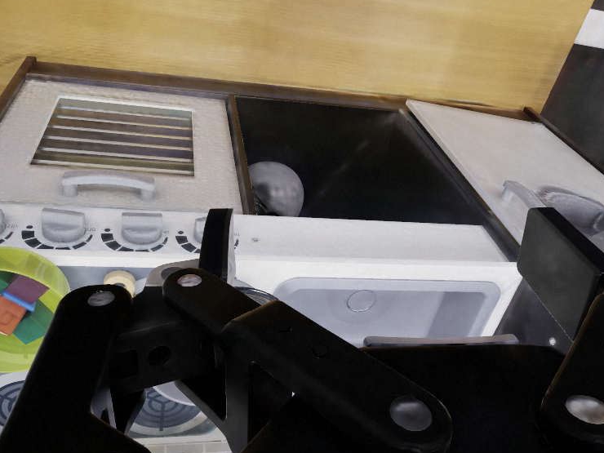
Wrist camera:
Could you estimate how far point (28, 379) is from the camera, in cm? 8.8
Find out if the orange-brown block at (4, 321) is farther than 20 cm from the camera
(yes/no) Yes
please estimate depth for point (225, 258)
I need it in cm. 13.0
